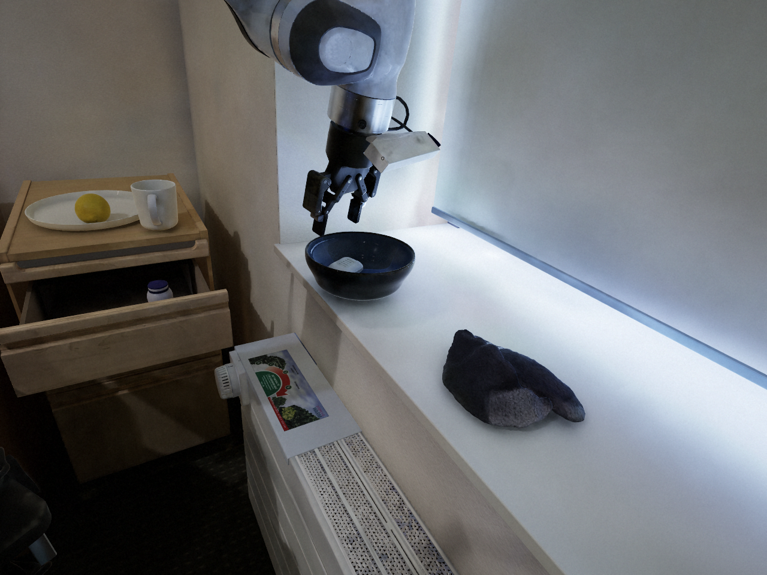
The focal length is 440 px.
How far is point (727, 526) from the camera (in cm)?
40.2
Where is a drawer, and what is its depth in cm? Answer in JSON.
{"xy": [169, 417], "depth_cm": 119.4}
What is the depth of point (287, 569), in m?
0.788
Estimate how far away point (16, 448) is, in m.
0.991
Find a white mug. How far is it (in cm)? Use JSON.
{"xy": [162, 199], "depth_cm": 98.5}
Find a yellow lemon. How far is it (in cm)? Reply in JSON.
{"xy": [91, 204], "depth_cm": 97.3}
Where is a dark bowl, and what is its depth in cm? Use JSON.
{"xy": [376, 280], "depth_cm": 66.1}
